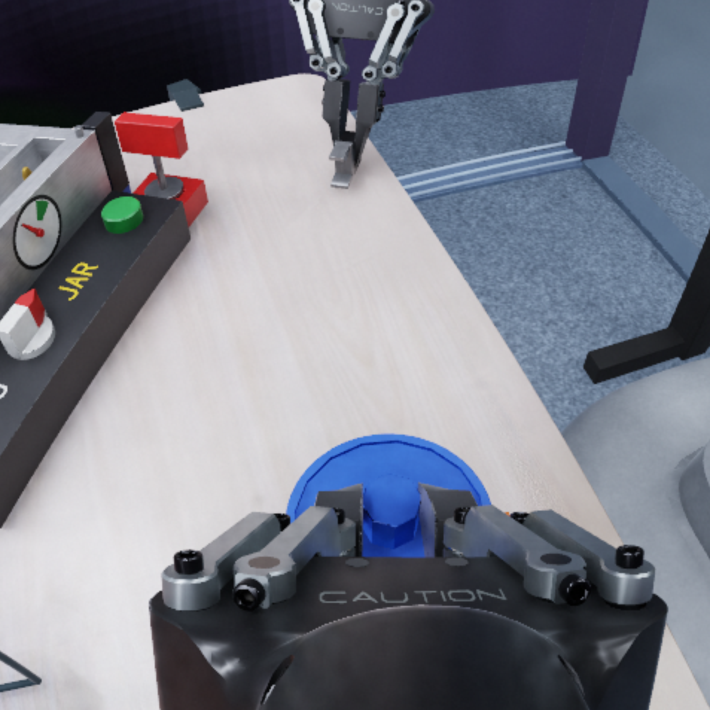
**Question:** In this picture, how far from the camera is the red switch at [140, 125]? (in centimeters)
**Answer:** 40.0 cm.

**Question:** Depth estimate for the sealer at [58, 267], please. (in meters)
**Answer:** 0.383 m.

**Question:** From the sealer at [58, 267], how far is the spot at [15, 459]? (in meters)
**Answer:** 0.123 m.

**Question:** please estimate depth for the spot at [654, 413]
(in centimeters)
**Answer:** 81.6 cm.

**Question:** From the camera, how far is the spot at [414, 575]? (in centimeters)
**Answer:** 13.0 cm.

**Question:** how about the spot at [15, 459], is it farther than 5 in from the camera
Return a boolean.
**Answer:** True

